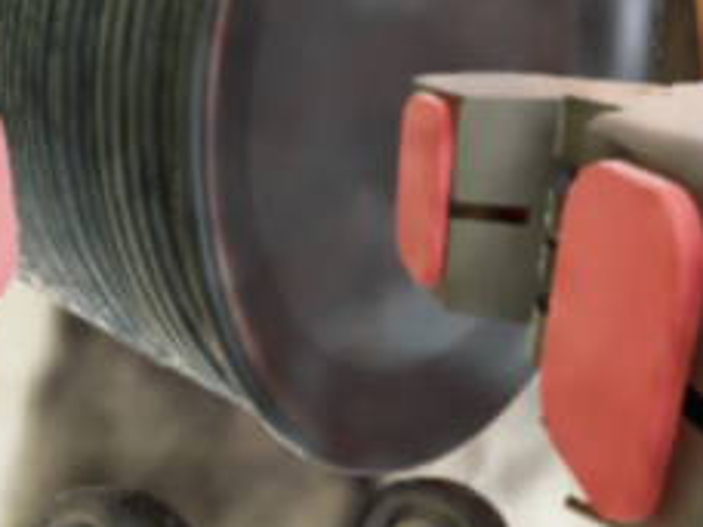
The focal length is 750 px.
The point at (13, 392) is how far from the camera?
39.7cm.
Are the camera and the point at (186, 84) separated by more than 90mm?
Yes.
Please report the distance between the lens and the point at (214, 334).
19.9cm.
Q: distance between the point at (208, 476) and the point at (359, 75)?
37.2cm.
